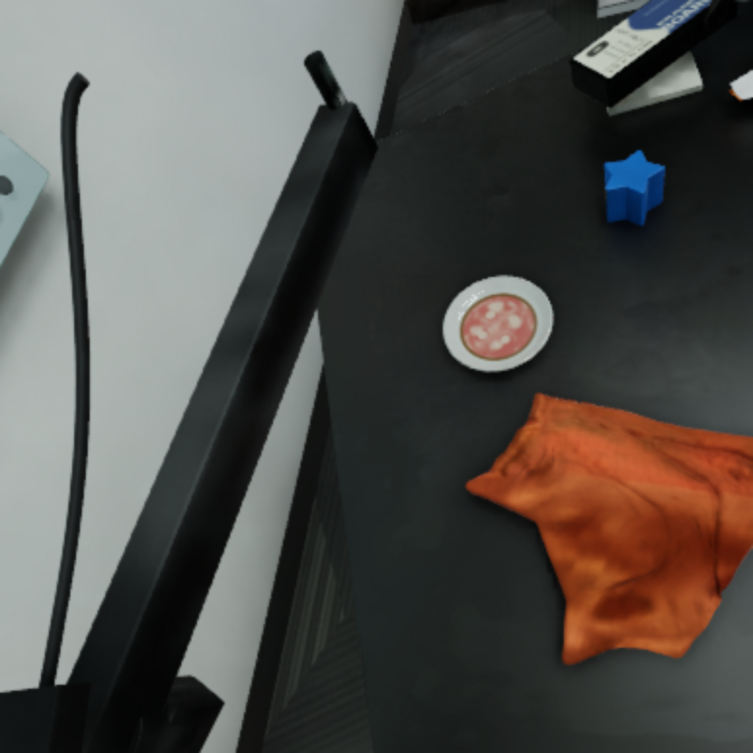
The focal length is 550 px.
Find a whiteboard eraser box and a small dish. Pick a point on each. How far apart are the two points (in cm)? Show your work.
Whiteboard eraser box: pixel (621, 77), depth ≈ 45.6 cm
Small dish: pixel (475, 320), depth ≈ 45.6 cm
Gap in the image plane ≈ 23.7 cm
Depth gap = 45.6 − 45.6 = 0.0 cm
Distance = √(gap in the image plane² + depth gap²) = √(23.7² + 0.0²) = 23.7 cm
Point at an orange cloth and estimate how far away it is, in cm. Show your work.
Location: (658, 584)
Edges: (594, 655), (643, 415)
Size in the image = √((643 − 594)² + (655 − 415)²) = 245 px
Real size ≈ 14.9 cm
Distance = focal length × real size ÷ size in the image = 550 × 14.9 ÷ 245 = 33.4 cm
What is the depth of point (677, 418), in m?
0.370
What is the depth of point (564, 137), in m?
0.518
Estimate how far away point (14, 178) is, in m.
0.663
